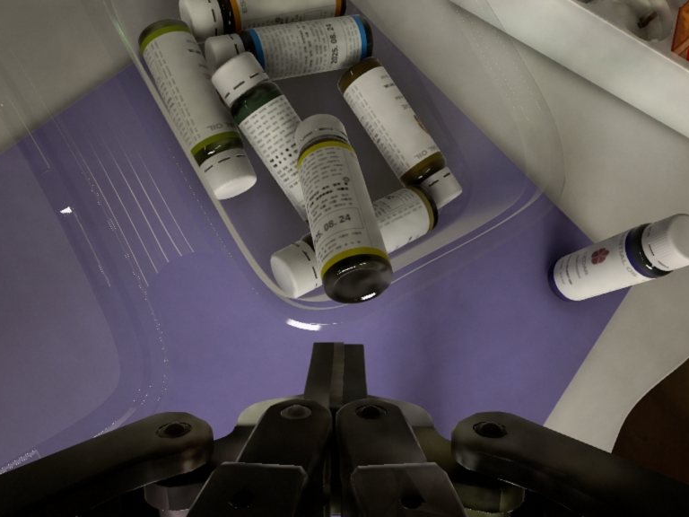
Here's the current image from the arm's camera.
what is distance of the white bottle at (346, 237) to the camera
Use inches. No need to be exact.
7 inches.
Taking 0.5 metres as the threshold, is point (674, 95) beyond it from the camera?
No.
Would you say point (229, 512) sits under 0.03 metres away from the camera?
No.
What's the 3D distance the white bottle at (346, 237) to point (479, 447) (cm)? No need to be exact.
11 centimetres.
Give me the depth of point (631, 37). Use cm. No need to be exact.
31 centimetres.
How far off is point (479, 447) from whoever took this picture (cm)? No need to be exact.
8 centimetres.
